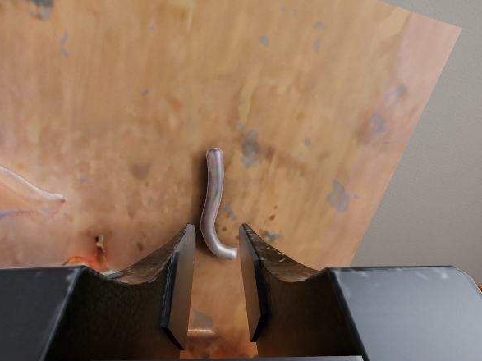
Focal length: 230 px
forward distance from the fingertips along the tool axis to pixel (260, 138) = 48 millimeters
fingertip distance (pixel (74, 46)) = 129 millimeters
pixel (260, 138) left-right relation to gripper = Right
